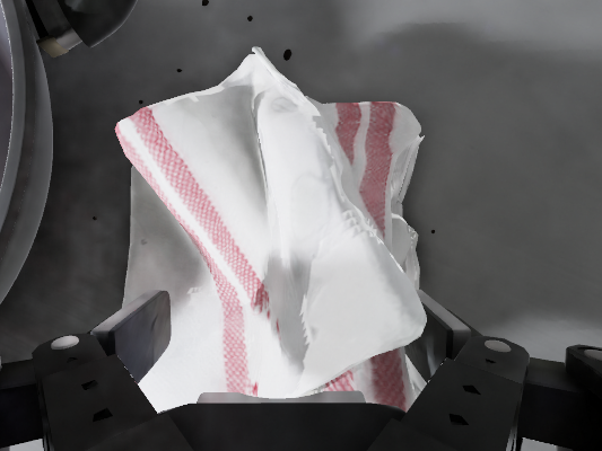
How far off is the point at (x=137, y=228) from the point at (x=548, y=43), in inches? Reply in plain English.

The 3D distance between the point at (x=548, y=43) and the point at (x=137, y=228) comes to 10 in.

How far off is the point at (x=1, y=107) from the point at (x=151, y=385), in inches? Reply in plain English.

The 3D distance between the point at (x=151, y=385) and the point at (x=1, y=107) comes to 7 in.

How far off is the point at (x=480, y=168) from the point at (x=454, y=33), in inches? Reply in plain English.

The 3D distance between the point at (x=454, y=33) and the point at (x=480, y=168) comes to 3 in.

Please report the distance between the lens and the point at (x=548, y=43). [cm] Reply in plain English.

From where the picture was taken, the point at (x=548, y=43) is about 19 cm away.

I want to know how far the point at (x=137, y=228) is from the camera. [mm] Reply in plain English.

The distance from the camera to the point at (x=137, y=228) is 157 mm.

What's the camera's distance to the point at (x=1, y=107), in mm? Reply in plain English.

Seen from the camera, the point at (x=1, y=107) lies at a depth of 170 mm.

